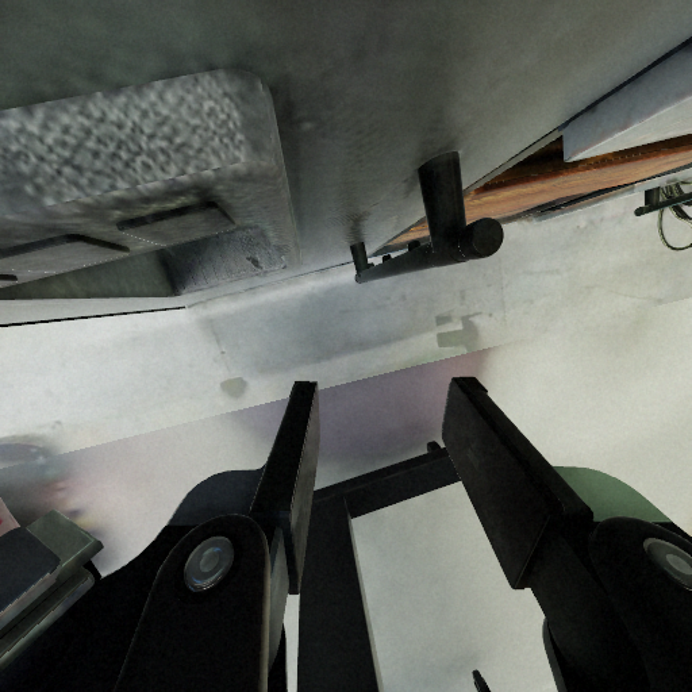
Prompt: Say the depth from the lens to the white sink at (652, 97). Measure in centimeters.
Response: 7.3

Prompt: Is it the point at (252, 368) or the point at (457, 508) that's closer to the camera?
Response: point at (252, 368)

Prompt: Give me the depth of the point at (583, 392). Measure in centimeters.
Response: 64.3

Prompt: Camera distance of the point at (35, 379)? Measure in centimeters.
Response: 45.3

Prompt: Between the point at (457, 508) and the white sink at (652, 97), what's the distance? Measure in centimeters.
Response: 79.9

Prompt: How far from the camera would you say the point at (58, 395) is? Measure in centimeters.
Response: 46.4

